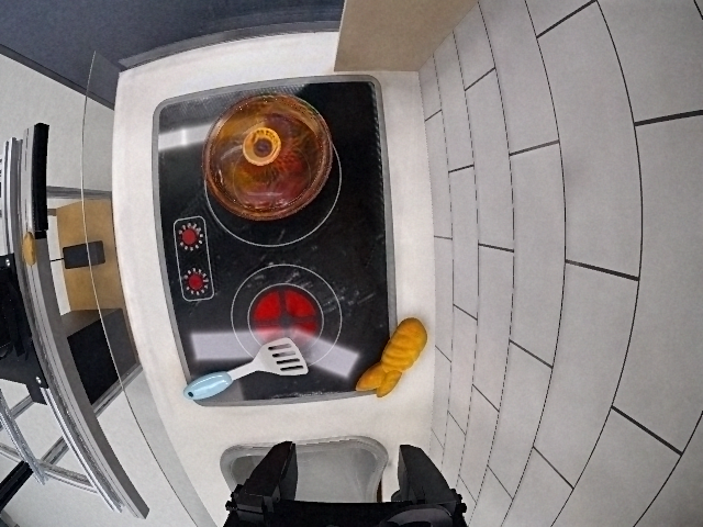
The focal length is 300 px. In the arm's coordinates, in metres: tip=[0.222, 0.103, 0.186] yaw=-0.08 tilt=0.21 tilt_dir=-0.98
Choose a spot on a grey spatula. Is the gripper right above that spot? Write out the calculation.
Grey spatula: at (199, 385)
Spot straight below the gripper: (331, 365)
Error right in the image ~ -0.117 m
Error up in the image ~ -0.016 m
Image right, in the arm's axes = (cos(yaw), sin(yaw)) = (cos(-0.08), sin(-0.08)) = (0.997, -0.080)
Image up, in the arm's axes = (-sin(yaw), cos(yaw)) = (0.080, 0.997)
Move = error right * image right + error up * image up = -0.117 * (0.997, -0.080) + (-0.016) * (0.080, 0.997) = (-0.118, -0.007) m
Goal = tip + move = (0.222, 0.103) + (-0.118, -0.007) = (0.104, 0.096) m
Length of the move = sqrt((-0.118)**2 + (-0.007)**2) = 0.118 m
Lined up (within 0.02 m)? 0.118 >= 0.02, so no
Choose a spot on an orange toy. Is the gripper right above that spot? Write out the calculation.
Orange toy: at (410, 336)
Spot straight below the gripper: (331, 365)
Error right in the image ~ 0.064 m
Error up in the image ~ 0.028 m
Image right, in the arm's axes = (cos(yaw), sin(yaw)) = (cos(-0.08), sin(-0.08)) = (0.997, -0.080)
Image up, in the arm's axes = (-sin(yaw), cos(yaw)) = (0.080, 0.997)
Move = error right * image right + error up * image up = 0.064 * (0.997, -0.080) + 0.028 * (0.080, 0.997) = (0.066, 0.023) m
Goal = tip + move = (0.222, 0.103) + (0.066, 0.023) = (0.288, 0.126) m
Length of the move = sqrt(0.066**2 + 0.023**2) = 0.070 m
Lined up (within 0.02 m)? 0.070 >= 0.02, so no
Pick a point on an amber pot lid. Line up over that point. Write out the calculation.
Amber pot lid: at (264, 138)
Spot straight below the gripper: (331, 365)
Error right in the image ~ -0.044 m
Error up in the image ~ 0.173 m
Image right, in the arm's axes = (cos(yaw), sin(yaw)) = (cos(-0.08), sin(-0.08)) = (0.997, -0.080)
Image up, in the arm's axes = (-sin(yaw), cos(yaw)) = (0.080, 0.997)
Move = error right * image right + error up * image up = -0.044 * (0.997, -0.080) + 0.173 * (0.080, 0.997) = (-0.030, 0.176) m
Goal = tip + move = (0.222, 0.103) + (-0.030, 0.176) = (0.192, 0.279) m
Length of the move = sqrt((-0.030)**2 + 0.176**2) = 0.179 m
Lined up to begin with (within 0.02 m)? 0.179 >= 0.02, so no
